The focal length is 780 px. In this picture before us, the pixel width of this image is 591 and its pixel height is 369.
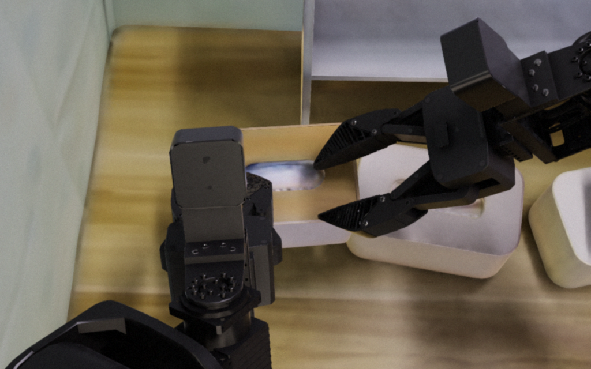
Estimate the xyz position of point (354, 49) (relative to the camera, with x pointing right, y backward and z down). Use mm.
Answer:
(61, -802, -139)

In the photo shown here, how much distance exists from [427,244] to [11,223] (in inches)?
16.14

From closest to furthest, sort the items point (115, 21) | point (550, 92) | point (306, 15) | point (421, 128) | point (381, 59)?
point (550, 92) < point (421, 128) < point (306, 15) < point (381, 59) < point (115, 21)

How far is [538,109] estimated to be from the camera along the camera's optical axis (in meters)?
0.54

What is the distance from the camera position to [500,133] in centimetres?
58.4

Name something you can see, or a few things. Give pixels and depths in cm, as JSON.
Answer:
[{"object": "cream tissue box", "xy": [386, 244], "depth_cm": 83.6}]

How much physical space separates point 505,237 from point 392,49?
0.751ft

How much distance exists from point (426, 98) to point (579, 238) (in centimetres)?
30.3

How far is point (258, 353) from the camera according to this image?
0.49 m

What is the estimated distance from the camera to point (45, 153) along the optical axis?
29.37 inches

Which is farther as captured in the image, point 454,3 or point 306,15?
point 454,3

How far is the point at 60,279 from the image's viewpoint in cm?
82.6

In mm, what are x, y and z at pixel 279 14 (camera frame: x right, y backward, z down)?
(-21, -992, -217)

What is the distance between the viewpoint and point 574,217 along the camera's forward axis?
32.61 inches

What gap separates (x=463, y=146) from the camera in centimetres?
59.2

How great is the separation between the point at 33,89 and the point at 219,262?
29.4cm

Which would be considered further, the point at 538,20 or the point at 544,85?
the point at 538,20

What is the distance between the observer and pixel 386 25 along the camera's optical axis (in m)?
0.81
